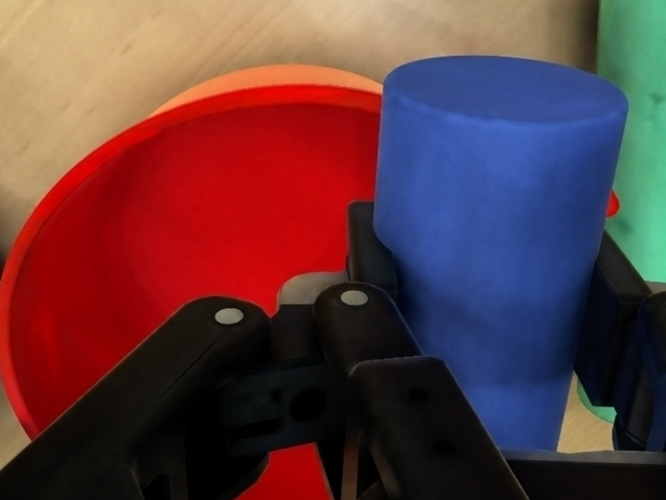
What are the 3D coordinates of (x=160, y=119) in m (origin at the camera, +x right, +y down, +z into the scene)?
(-0.040, -0.030, 0.194)

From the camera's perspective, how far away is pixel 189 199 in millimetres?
283

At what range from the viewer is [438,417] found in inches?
3.61

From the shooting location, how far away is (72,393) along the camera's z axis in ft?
0.817

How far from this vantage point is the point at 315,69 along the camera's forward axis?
246 mm

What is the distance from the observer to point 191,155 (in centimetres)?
27.7

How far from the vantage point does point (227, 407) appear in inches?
4.59

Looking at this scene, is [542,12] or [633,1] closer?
[633,1]

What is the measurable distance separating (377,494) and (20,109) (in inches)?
8.68

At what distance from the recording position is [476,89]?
13.6 centimetres

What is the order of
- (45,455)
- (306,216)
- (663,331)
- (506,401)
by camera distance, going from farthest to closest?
1. (306,216)
2. (506,401)
3. (663,331)
4. (45,455)

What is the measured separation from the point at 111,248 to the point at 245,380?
0.181m

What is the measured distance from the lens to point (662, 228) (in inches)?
10.06

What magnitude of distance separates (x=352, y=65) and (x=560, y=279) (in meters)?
0.149

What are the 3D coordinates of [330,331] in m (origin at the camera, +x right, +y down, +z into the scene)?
(0.000, 0.011, 0.115)

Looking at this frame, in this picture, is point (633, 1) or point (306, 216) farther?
point (306, 216)

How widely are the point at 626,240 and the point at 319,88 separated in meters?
0.120

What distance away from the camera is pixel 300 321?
12.7 cm

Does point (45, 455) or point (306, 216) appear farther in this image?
point (306, 216)

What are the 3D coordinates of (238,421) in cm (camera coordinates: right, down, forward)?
(-1.3, 2.4, 11.8)

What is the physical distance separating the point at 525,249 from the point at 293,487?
15.8 cm

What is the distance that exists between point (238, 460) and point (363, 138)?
0.556 feet

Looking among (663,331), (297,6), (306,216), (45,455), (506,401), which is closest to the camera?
(45,455)
